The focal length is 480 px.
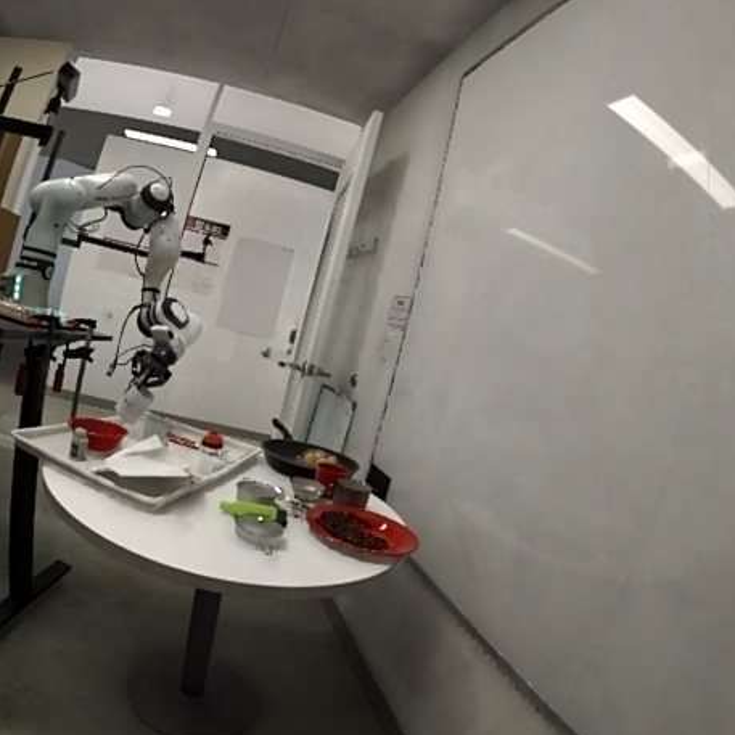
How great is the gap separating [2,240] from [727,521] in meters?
3.15

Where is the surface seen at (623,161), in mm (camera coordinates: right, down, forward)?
(573, -456, 886)

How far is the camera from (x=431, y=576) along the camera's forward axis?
1.23 m

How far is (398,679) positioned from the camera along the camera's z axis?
1.22 m

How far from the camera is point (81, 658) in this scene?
1084mm

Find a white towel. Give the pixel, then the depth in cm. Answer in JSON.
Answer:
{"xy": [160, 462], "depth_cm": 93.2}

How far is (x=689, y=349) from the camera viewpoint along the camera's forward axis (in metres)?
0.68

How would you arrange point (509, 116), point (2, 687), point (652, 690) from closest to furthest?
point (652, 690) → point (2, 687) → point (509, 116)

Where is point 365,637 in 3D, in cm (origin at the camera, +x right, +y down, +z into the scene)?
(0.7, 94.3, 147.8)

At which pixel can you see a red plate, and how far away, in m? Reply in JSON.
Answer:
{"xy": [406, 541], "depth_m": 1.008}

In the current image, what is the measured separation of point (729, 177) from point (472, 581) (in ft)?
3.39

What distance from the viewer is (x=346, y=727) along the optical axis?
117.6 centimetres

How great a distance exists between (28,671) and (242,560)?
0.95 m

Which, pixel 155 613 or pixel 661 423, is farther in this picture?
pixel 155 613

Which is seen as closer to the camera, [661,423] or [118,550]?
[118,550]

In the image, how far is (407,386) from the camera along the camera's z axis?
1.67 m

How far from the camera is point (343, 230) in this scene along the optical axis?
2.06 meters

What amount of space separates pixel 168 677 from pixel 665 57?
2107mm

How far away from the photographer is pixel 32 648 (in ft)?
3.34
